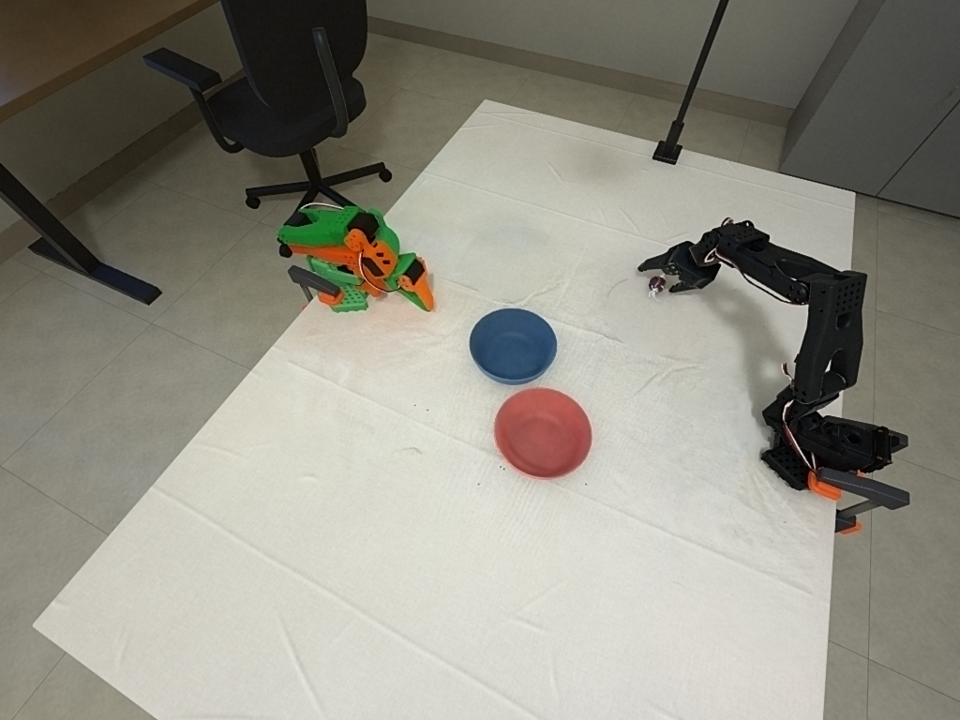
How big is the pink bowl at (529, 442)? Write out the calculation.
Physical span ≈ 12.7 cm
Edge pixels: (494, 433), (592, 433)
Span in pixels = 592 − 494 = 98 px
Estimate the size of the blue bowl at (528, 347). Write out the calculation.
Physical span ≈ 12.7 cm
Edge pixels: (469, 346), (556, 346)
Span in pixels = 556 − 469 = 87 px
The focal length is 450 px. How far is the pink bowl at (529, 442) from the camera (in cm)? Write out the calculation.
Depth = focal length × physical span ÷ span in pixels = 450 × 12.7 ÷ 98 = 58.3 cm
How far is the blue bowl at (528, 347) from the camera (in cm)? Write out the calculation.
Depth = focal length × physical span ÷ span in pixels = 450 × 12.7 ÷ 87 = 65.7 cm
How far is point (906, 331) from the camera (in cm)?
163.0
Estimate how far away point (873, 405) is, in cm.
147.5
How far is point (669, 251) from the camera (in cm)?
69.3
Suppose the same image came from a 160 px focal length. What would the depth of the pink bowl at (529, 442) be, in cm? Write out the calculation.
Depth = focal length × physical span ÷ span in pixels = 160 × 12.7 ÷ 98 = 20.7 cm
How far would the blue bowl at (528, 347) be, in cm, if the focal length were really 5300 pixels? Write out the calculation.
Depth = focal length × physical span ÷ span in pixels = 5300 × 12.7 ÷ 87 = 773.7 cm
